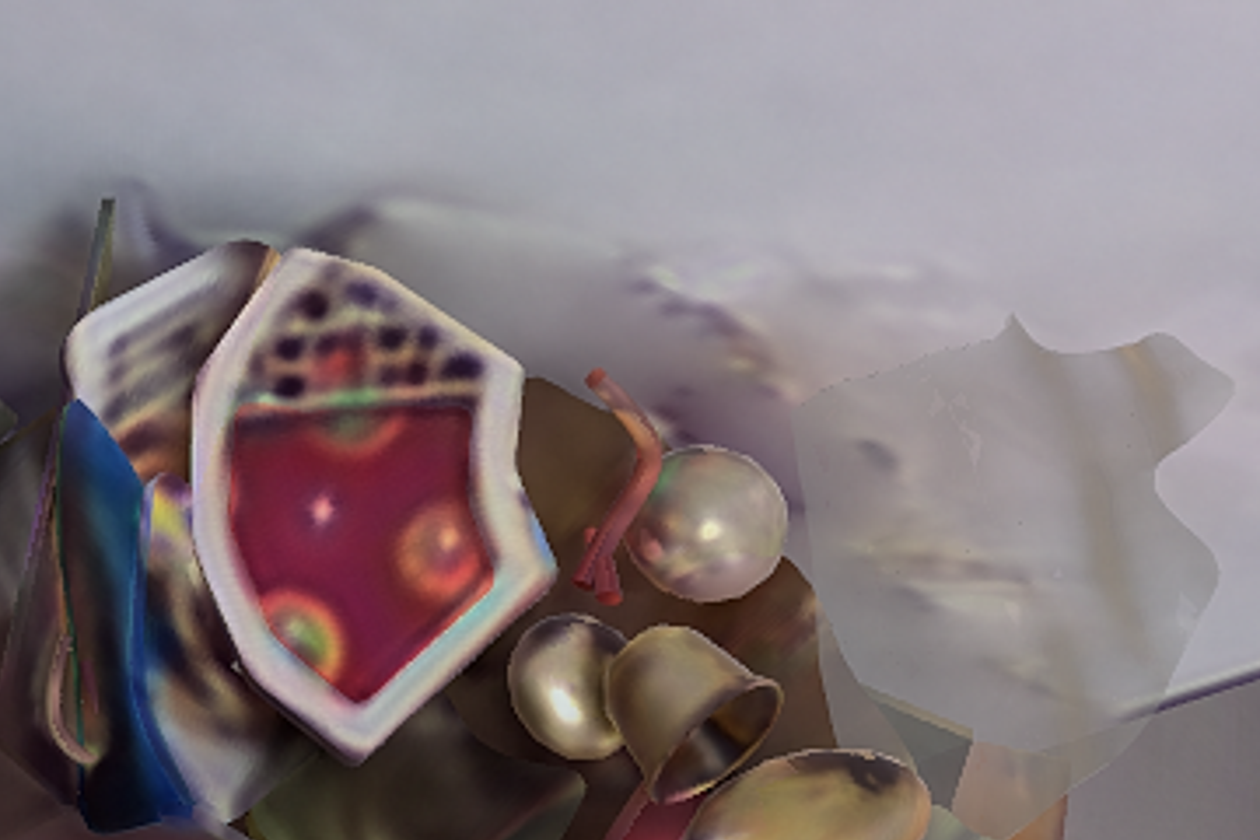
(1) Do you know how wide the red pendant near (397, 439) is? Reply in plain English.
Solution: Something like 7.1 centimeters.
